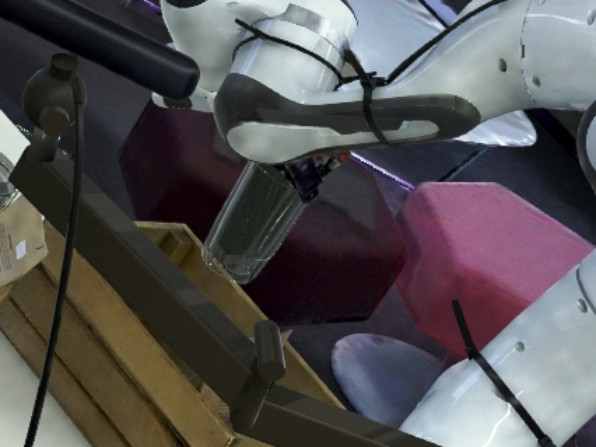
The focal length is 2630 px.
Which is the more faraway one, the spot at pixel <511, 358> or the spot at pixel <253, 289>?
spot at pixel <253, 289>
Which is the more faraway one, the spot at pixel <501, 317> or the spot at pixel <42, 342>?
spot at pixel <501, 317>
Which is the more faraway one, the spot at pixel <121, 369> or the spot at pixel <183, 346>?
spot at pixel <121, 369>
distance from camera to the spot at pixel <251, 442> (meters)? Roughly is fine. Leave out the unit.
2.7
